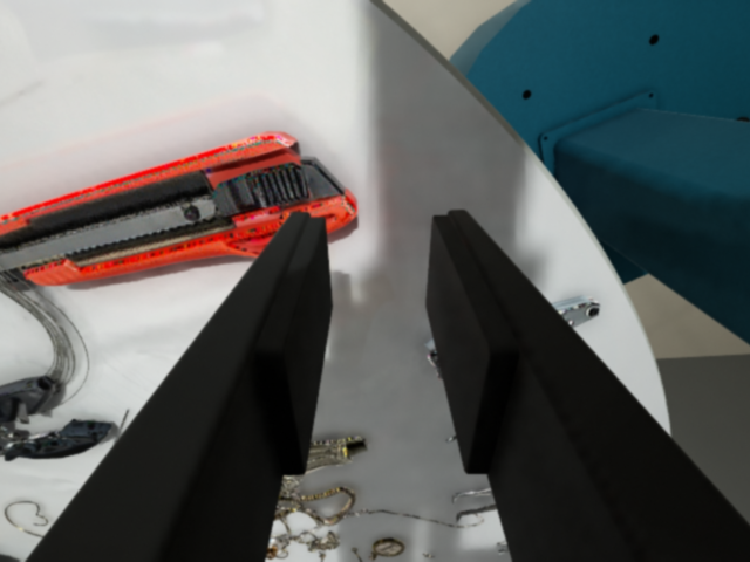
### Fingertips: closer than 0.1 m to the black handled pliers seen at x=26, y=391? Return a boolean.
false

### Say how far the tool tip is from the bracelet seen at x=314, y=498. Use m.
about 0.216 m

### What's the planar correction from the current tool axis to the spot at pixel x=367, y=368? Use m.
left by 0.003 m; down by 0.093 m

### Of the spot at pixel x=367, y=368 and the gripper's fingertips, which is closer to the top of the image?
the gripper's fingertips

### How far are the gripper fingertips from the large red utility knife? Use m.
about 0.088 m

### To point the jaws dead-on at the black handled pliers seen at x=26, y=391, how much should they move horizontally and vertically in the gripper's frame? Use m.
left by 0.168 m; down by 0.097 m

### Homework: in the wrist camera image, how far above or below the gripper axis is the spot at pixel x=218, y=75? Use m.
up by 0.035 m

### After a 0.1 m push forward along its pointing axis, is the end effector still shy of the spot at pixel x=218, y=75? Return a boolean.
false

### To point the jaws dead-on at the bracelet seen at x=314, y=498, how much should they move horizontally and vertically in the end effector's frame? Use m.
left by 0.038 m; down by 0.204 m

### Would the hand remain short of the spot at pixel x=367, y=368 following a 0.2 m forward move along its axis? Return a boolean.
false

